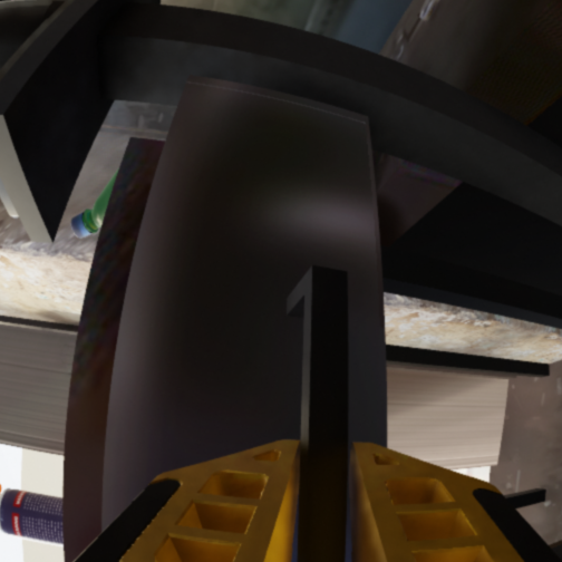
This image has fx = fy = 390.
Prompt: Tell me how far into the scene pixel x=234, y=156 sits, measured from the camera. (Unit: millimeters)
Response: 140 millimeters

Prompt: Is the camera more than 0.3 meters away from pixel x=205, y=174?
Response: No

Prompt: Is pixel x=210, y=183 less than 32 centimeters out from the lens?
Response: Yes

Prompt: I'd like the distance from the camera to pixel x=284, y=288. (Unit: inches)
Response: 4.9 inches

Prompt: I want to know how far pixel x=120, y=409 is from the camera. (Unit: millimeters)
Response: 96 millimeters

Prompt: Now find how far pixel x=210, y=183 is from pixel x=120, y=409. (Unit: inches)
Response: 3.2 inches

